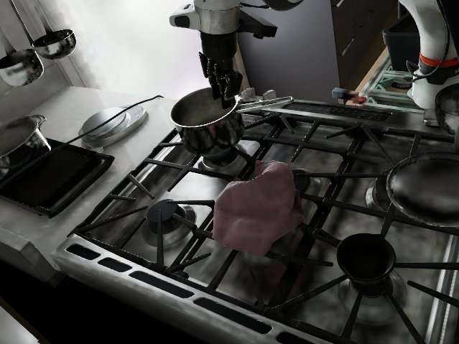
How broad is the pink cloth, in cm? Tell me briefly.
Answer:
Looks like 19.5cm.
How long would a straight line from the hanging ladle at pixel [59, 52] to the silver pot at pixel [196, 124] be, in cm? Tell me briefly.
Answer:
Best guess: 41.3cm.
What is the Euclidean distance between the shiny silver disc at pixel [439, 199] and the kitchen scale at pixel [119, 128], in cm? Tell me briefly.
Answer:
Looks like 108.7cm.
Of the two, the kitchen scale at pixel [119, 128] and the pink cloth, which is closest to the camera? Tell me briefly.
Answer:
The pink cloth is the nearer one.
